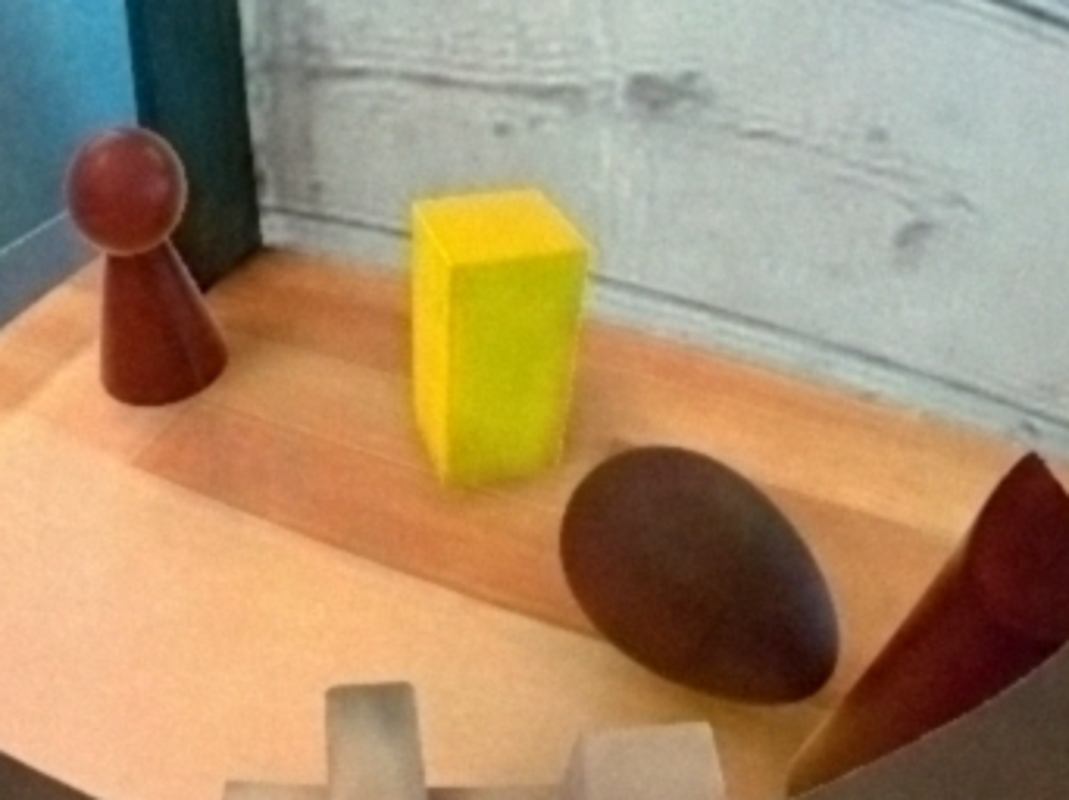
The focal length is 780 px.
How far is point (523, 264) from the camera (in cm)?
14.3
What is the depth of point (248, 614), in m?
0.153
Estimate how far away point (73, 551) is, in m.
0.164
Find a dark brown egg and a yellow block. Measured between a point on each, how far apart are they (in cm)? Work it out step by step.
Dark brown egg: pixel (745, 635), depth ≈ 11.4 cm
Yellow block: pixel (482, 398), depth ≈ 16.2 cm
Gap in the image plane ≈ 5.5 cm
Depth gap = 16.2 - 11.4 = 4.8 cm
Straight-line distance = √(gap in the image plane² + depth gap²) = √(5.5² + 4.8²) = 7.3 cm
